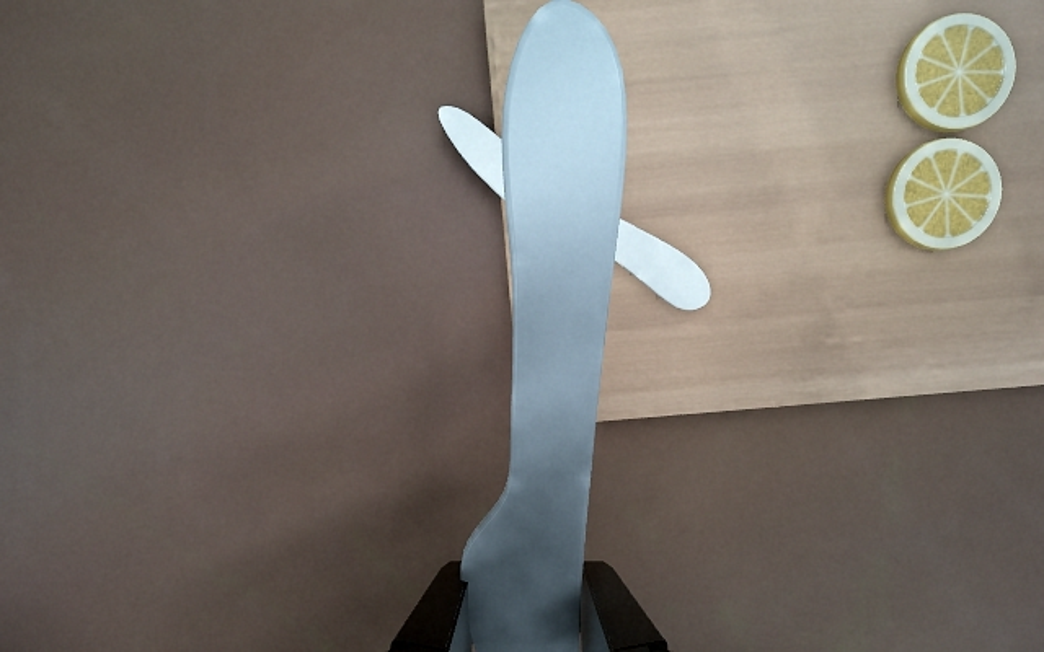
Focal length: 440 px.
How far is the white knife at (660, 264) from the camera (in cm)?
23.9
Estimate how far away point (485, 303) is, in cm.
26.5
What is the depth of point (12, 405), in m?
0.272
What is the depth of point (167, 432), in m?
0.273
